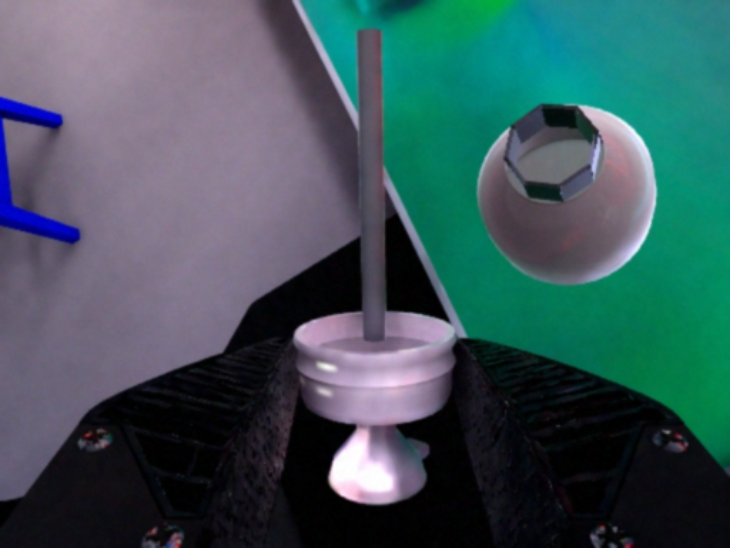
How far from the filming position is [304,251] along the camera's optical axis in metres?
1.17

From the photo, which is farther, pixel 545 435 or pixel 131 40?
pixel 131 40

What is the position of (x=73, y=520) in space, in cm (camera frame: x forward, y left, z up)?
(6.9, 3.5, -3.0)

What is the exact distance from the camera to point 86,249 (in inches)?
55.84

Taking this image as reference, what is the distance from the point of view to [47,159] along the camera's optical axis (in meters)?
1.53

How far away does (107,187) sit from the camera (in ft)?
4.67

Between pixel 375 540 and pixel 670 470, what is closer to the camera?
pixel 670 470

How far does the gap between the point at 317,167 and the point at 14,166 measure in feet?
3.14

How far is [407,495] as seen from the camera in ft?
0.40

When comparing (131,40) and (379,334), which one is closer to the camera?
(379,334)

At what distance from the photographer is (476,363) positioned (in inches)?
4.39

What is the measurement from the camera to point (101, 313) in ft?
4.47

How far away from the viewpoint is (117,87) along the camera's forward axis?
1470 millimetres

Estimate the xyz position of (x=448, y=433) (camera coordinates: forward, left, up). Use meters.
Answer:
(0.701, -0.102, -0.195)

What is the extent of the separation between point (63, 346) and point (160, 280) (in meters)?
0.32

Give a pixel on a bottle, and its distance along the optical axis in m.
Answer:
(539, 171), 0.261 m

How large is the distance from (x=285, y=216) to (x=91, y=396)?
24.93 inches

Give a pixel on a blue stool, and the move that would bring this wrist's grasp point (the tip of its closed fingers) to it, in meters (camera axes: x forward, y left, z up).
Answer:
(42,119), offset (1.342, 0.838, 0.419)

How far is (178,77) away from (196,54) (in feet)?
0.23
